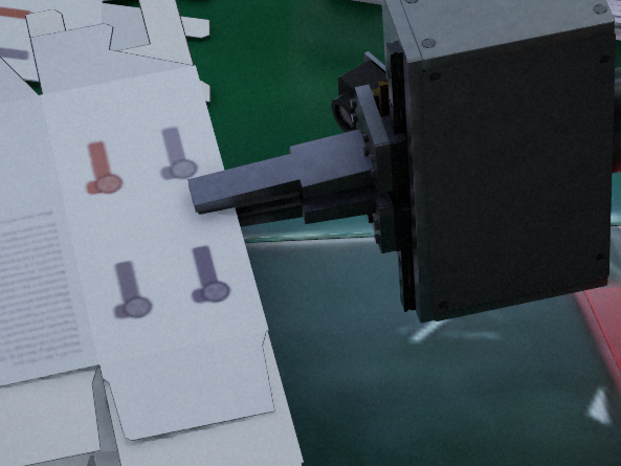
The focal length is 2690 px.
depth of point (x=175, y=203)
(in centimeters) Digits only. -> 108.2
Say the depth of point (x=535, y=258). (in centimeters) Digits only. -> 111.8
Need depth of point (x=239, y=318) from the camera. (in centimeters) Digits only. -> 103.7
Measure how far point (x=581, y=230) and point (x=613, y=336) are from each other. (in centimeters) Digits only. -> 12.8
Tell me the distance between the camera and point (x=85, y=190). (in centimeters) Digits only. -> 109.0
Estimate the distance that separates point (x=175, y=203) and point (x=103, y=114). (in centimeters) Digits only. -> 6.3
